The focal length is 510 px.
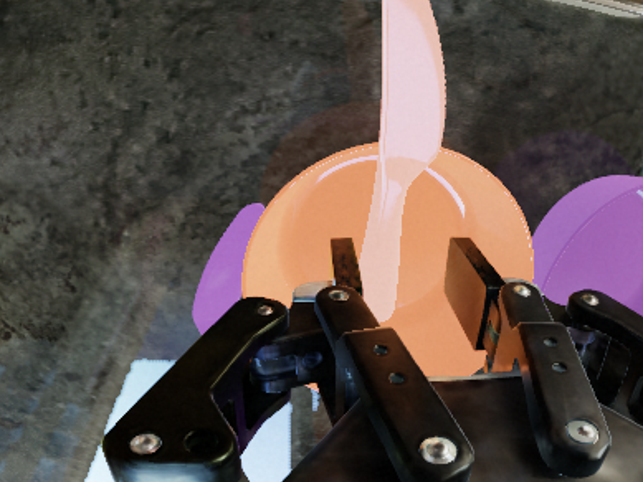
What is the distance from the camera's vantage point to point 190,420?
83mm

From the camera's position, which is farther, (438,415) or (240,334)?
(240,334)

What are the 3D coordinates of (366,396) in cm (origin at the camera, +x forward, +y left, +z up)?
(8.7, -0.8, -2.7)

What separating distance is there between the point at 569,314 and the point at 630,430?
0.045 metres

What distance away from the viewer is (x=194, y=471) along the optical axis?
74 millimetres

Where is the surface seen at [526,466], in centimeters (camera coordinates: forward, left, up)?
(7.5, -3.4, -3.7)

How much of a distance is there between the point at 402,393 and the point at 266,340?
0.125ft

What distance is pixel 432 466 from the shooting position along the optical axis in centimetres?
6.9

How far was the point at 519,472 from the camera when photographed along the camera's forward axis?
7.4 centimetres

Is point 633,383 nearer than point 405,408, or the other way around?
point 405,408

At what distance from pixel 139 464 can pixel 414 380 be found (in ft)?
0.161

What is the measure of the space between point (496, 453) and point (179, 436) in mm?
54

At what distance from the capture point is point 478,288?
0.142m

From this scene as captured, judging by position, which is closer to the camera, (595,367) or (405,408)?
(405,408)

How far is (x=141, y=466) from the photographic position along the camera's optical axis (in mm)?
73

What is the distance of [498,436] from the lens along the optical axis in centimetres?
8.2

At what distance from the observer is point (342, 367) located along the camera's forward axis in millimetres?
103

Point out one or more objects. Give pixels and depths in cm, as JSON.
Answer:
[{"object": "pink utensil", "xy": [404, 162], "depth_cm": 17.9}]
